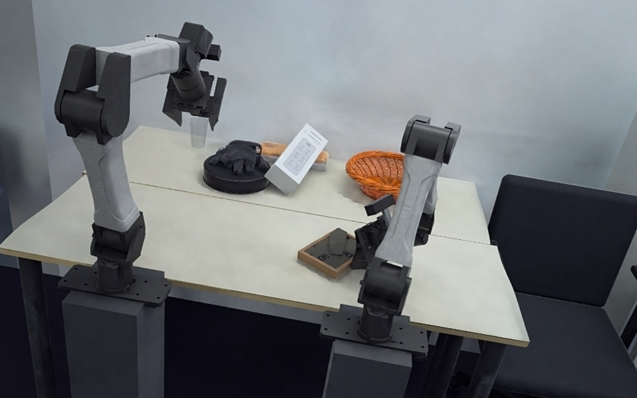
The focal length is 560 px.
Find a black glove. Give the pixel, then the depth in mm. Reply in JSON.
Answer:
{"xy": [240, 152], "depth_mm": 1743}

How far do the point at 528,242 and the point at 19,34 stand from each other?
1.89 m

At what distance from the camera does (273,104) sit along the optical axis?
6.414ft

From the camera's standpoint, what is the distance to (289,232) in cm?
153.0

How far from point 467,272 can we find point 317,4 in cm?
95.1

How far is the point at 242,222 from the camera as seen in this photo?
154.5 cm

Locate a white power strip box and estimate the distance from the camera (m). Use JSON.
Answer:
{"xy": [292, 167], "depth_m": 1.695}

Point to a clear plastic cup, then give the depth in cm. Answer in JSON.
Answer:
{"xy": [200, 132], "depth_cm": 189.3}

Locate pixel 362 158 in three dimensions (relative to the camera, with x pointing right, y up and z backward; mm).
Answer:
(147, 135, -1873)

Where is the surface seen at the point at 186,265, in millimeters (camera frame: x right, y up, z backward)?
(-313, -159, -1341)

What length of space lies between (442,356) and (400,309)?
0.83 metres

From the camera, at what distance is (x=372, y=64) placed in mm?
1851

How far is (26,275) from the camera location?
1.36m

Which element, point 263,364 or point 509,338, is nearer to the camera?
point 509,338

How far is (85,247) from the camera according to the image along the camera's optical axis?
53.20 inches

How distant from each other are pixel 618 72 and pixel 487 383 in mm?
1087

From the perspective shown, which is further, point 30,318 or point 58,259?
point 30,318

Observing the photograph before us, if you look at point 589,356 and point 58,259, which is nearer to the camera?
point 58,259

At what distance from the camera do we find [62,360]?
2.02 metres

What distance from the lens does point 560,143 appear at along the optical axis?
6.231 ft
